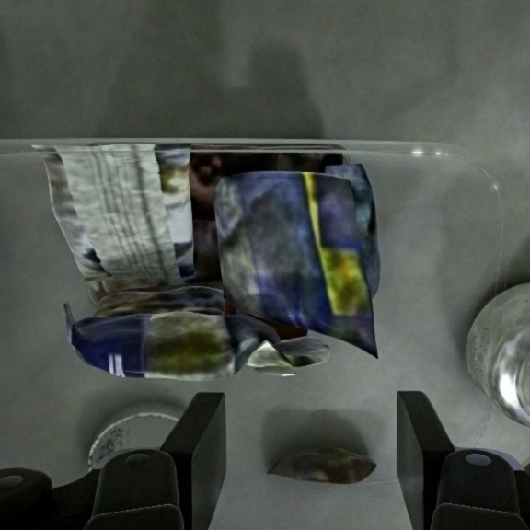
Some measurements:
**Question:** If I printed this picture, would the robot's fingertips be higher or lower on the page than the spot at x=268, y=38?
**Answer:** lower

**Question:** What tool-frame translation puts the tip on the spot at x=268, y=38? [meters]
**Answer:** left 0.022, up 0.144, forward 0.138

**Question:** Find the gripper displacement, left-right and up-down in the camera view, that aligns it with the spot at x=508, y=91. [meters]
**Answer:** right 0.107, up 0.124

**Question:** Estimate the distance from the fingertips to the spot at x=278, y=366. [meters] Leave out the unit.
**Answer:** 0.073

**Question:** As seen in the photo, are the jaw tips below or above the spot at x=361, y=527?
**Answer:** above

